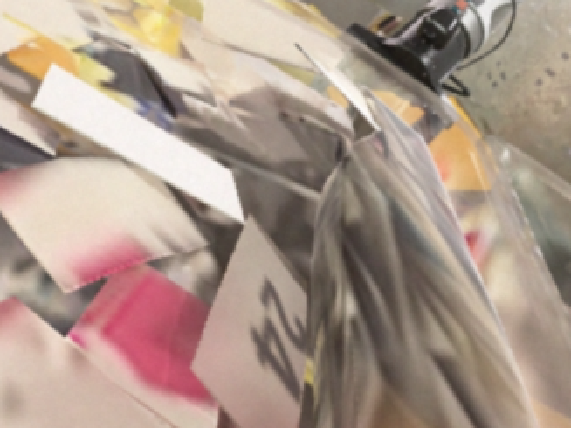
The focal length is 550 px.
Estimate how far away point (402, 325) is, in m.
0.095
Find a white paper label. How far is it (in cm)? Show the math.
Location: (184, 161)
Edges: (42, 84), (240, 204)
Size in pixels = sqrt((240 - 42)^2 + (204 - 84)^2) = 232 px
True size: about 4.6 cm
Distance from the camera = focal length * true size / size in pixels = 550 * 4.6 / 232 = 10.9 cm
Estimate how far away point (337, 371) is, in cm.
8.7
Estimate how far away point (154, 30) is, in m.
0.170
